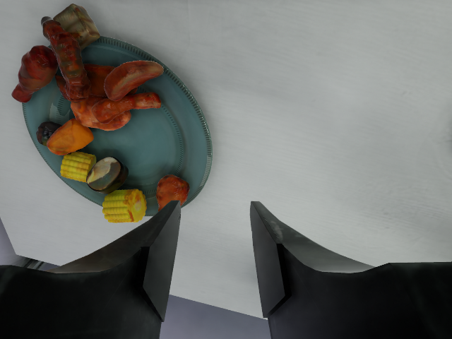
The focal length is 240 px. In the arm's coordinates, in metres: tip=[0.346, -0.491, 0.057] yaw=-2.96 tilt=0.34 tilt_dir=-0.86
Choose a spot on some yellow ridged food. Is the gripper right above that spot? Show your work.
Yellow ridged food: pixel (116, 201)
Going straight down, the gripper lands at: (237, 111)
Gap right in the image: about -0.137 m
Gap up in the image: about -0.105 m
Image right, in the arm's axes = (cos(yaw), sin(yaw)) = (cos(-2.96), sin(-2.96)) = (-0.984, -0.181)
Image up, in the arm's axes = (-sin(yaw), cos(yaw)) = (0.181, -0.984)
Move = gap right * image right + gap up * image up = -0.137 * (-0.984, -0.181) + (-0.105) * (0.181, -0.984) = (0.116, 0.128) m
New position = tip + move = (0.346, -0.491) + (0.116, 0.128) = (0.462, -0.363) m
Length of the move = sqrt(0.116^2 + 0.128^2) = 0.173 m
Lined up (within 0.02 m)? 0.173 >= 0.02, so no
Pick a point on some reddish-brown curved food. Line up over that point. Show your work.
Reddish-brown curved food: pixel (135, 74)
Going straight down, the gripper lands at: (237, 111)
Gap right in the image: about -0.087 m
Gap up in the image: about 0.043 m
Image right, in the arm's axes = (cos(yaw), sin(yaw)) = (cos(-2.96), sin(-2.96)) = (-0.984, -0.181)
Image up, in the arm's axes = (-sin(yaw), cos(yaw)) = (0.181, -0.984)
Move = gap right * image right + gap up * image up = -0.087 * (-0.984, -0.181) + 0.043 * (0.181, -0.984) = (0.093, -0.027) m
New position = tip + move = (0.346, -0.491) + (0.093, -0.027) = (0.439, -0.518) m
Length of the move = sqrt(0.093^2 + (-0.027)^2) = 0.097 m
Already lined up (within 0.02 m)? 0.097 >= 0.02, so no
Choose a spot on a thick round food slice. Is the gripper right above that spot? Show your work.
Thick round food slice: pixel (109, 167)
Going straight down, the gripper lands at: (237, 111)
Gap right in the image: about -0.147 m
Gap up in the image: about -0.068 m
Image right, in the arm's axes = (cos(yaw), sin(yaw)) = (cos(-2.96), sin(-2.96)) = (-0.984, -0.181)
Image up, in the arm's axes = (-sin(yaw), cos(yaw)) = (0.181, -0.984)
Move = gap right * image right + gap up * image up = -0.147 * (-0.984, -0.181) + (-0.068) * (0.181, -0.984) = (0.132, 0.094) m
New position = tip + move = (0.346, -0.491) + (0.132, 0.094) = (0.478, -0.397) m
Length of the move = sqrt(0.132^2 + 0.094^2) = 0.162 m
Lined up (within 0.02 m)? 0.162 >= 0.02, so no
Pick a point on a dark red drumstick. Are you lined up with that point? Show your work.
Dark red drumstick: pixel (32, 76)
Going straight down, the gripper lands at: (237, 111)
Gap right in the image: about -0.196 m
Gap up in the image: about 0.034 m
Image right, in the arm's axes = (cos(yaw), sin(yaw)) = (cos(-2.96), sin(-2.96)) = (-0.984, -0.181)
Image up, in the arm's axes = (-sin(yaw), cos(yaw)) = (0.181, -0.984)
Move = gap right * image right + gap up * image up = -0.196 * (-0.984, -0.181) + 0.034 * (0.181, -0.984) = (0.199, 0.002) m
New position = tip + move = (0.346, -0.491) + (0.199, 0.002) = (0.545, -0.489) m
Length of the move = sqrt(0.199^2 + 0.002^2) = 0.199 m
Lined up (within 0.02 m)? 0.199 >= 0.02, so no
